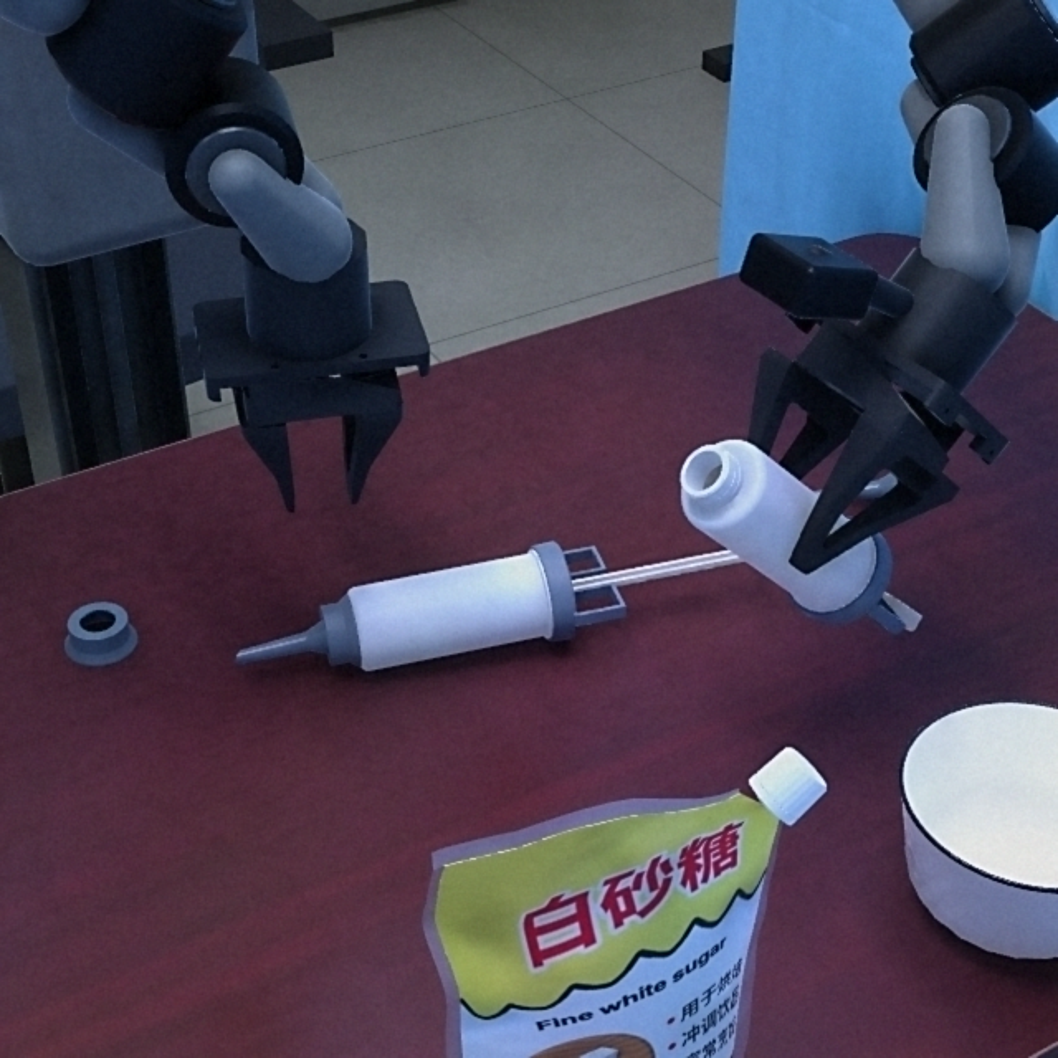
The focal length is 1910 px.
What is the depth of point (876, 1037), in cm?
80.4
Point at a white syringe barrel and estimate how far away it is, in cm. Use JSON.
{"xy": [748, 501], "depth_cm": 82.0}
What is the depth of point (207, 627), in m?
1.017
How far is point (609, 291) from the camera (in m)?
2.782
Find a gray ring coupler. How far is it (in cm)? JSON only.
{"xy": [91, 645], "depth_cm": 98.8}
